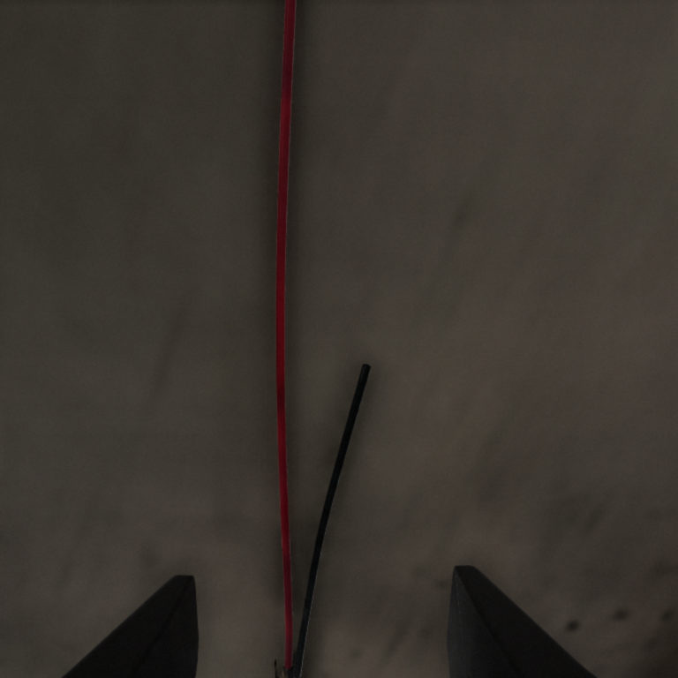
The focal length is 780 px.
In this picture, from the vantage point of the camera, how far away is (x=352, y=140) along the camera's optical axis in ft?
0.316

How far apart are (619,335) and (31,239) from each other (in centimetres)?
8.0

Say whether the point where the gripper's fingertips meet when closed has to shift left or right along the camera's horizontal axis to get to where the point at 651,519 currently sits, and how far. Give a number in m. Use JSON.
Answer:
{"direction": "right", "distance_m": 0.050}

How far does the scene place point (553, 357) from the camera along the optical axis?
0.357 ft

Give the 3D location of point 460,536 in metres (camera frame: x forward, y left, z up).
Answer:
(0.121, -0.019, -0.031)

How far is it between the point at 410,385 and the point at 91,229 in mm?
48

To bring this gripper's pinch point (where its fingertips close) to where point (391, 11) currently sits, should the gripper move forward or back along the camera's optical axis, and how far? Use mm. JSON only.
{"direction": "back", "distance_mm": 21}

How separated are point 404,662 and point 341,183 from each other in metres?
0.082

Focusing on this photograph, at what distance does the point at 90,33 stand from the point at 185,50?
0.011m

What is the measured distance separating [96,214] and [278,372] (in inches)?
1.24

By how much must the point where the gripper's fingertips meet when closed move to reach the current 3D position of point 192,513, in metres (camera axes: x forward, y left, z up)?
(0.007, 0.020, 0.012)

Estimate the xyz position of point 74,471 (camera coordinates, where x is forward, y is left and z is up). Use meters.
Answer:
(0.115, 0.039, -0.020)

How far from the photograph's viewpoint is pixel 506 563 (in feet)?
0.404

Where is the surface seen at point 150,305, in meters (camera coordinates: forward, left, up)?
(0.105, 0.025, 0.004)

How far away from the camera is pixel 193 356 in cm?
10.8

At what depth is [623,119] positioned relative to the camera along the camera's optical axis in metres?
0.096

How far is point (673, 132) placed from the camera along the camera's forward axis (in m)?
0.097

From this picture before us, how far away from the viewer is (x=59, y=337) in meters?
0.106

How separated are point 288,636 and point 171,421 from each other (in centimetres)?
4.1

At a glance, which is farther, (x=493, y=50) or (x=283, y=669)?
(x=283, y=669)

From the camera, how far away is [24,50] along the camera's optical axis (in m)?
0.092

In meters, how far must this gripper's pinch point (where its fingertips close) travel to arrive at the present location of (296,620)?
0.018

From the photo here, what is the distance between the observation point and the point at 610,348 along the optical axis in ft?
0.355

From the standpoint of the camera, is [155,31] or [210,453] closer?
[155,31]
